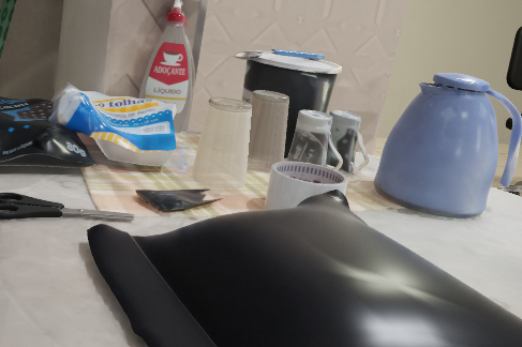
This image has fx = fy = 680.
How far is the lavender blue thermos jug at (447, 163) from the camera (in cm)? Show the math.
Actual size: about 16.1 cm
Endpoints: (431, 215), (470, 90)
Apparent size = sqrt((470 - 431)^2 + (215 - 90)^2) = 131 px
Distance from the camera = focal length * actual size / apparent size = 680 * 16.1 / 131 = 83.6 cm
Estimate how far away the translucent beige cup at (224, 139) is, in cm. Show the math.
Actual size: about 11.5 cm
Endpoints: (216, 188), (231, 98)
Apparent size = sqrt((231 - 216)^2 + (188 - 98)^2) = 91 px
Distance from the camera = focal length * actual size / apparent size = 680 * 11.5 / 91 = 85.9 cm
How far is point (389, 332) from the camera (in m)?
0.43
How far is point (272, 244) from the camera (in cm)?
50.8
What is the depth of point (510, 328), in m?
0.47
